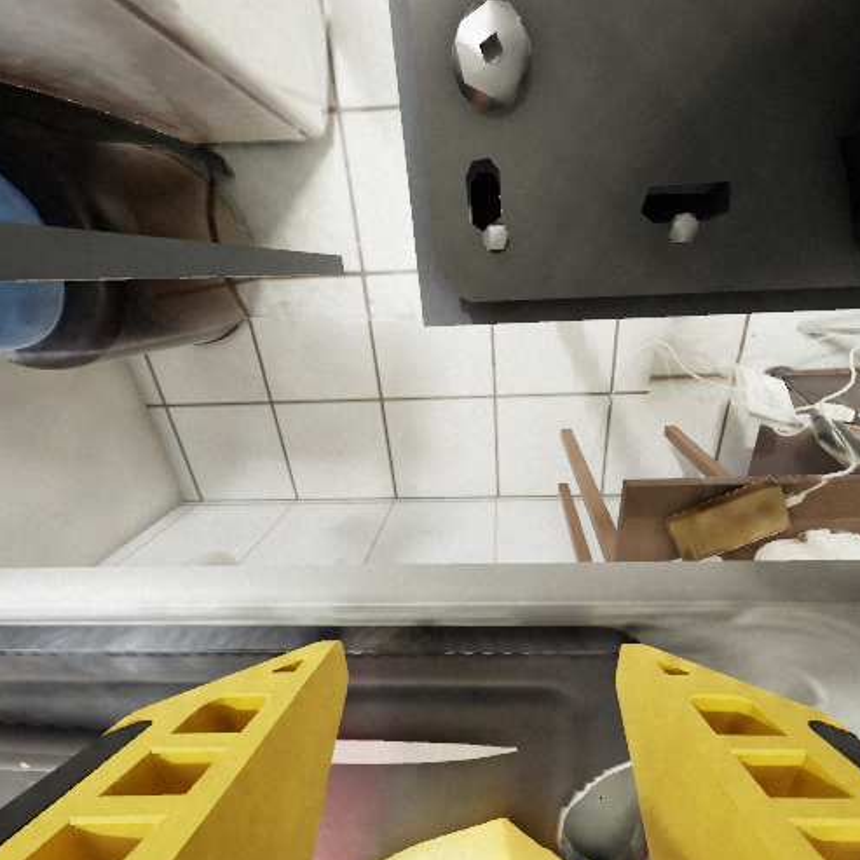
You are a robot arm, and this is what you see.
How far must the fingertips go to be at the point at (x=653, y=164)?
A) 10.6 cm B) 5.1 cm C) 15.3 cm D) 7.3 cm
A) 10.6 cm

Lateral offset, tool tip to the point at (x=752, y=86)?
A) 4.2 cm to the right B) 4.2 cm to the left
A) 4.2 cm to the right

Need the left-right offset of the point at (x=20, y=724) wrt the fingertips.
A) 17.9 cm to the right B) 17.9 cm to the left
B) 17.9 cm to the left

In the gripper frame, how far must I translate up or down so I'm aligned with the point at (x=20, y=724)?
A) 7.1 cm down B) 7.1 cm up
A) 7.1 cm down

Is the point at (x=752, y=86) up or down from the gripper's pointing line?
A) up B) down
A) up

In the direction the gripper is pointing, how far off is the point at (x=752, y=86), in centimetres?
0.8 cm.

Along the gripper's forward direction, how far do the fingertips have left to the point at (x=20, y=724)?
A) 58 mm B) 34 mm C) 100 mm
B) 34 mm

